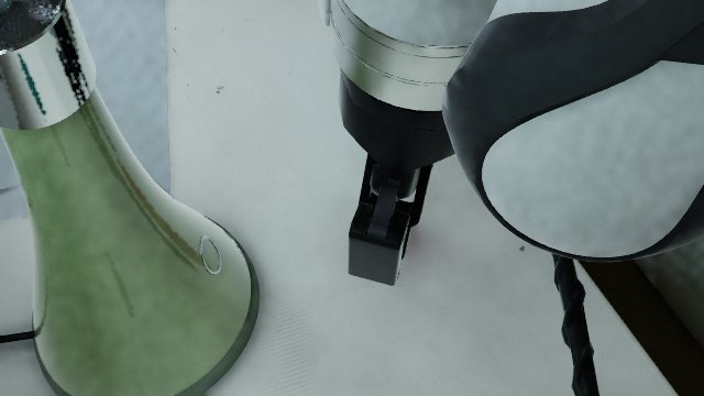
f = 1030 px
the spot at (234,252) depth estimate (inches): 24.3
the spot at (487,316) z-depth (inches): 24.2
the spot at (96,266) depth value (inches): 20.3
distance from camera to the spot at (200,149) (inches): 27.3
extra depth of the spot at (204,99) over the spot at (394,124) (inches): 9.2
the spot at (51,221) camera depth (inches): 19.4
